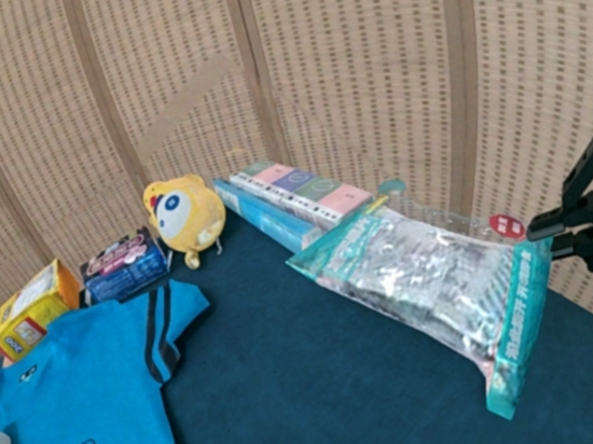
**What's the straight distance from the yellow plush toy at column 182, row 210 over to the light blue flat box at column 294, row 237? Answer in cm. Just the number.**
16.3

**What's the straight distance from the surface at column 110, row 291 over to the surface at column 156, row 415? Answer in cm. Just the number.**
23.7

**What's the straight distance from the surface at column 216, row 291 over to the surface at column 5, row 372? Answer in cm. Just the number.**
41.7

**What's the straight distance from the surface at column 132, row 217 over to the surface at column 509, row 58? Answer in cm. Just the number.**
118.5

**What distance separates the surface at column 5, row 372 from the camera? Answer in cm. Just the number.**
31.3

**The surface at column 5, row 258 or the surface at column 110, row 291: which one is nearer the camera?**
surface at column 110, row 291

